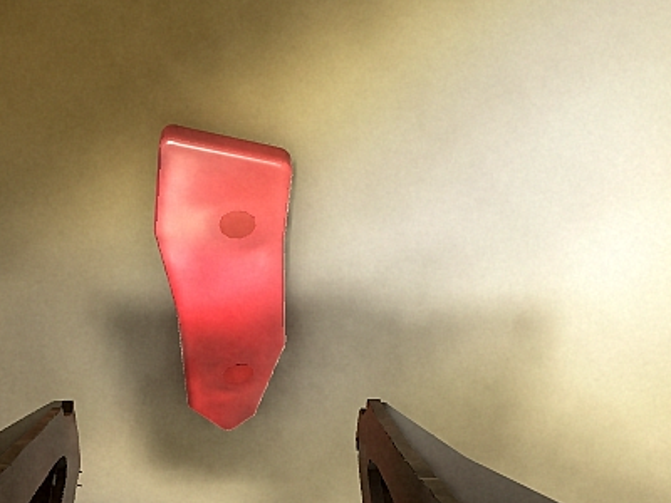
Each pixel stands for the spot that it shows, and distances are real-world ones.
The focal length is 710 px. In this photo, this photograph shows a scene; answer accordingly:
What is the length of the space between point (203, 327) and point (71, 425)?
1.80 inches

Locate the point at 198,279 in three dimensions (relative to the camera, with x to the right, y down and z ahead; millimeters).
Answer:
(-32, 6, 159)

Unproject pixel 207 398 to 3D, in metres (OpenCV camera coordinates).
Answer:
(-0.036, 0.041, 0.190)

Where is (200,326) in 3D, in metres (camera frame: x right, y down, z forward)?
(-0.034, 0.018, 0.170)

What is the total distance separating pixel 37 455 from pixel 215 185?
6.2 cm

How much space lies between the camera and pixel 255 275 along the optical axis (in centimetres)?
16.0

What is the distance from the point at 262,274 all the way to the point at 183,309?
0.022m

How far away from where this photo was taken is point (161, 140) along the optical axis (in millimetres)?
135

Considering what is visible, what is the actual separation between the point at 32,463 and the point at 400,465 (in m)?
0.059

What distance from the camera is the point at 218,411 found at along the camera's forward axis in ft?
0.638

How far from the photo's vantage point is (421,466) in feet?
0.341

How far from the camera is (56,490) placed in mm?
126

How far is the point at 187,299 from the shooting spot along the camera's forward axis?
16.3 cm

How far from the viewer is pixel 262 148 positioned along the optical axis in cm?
14.2

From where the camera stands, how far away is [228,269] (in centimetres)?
15.8

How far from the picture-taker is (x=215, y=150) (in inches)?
5.39
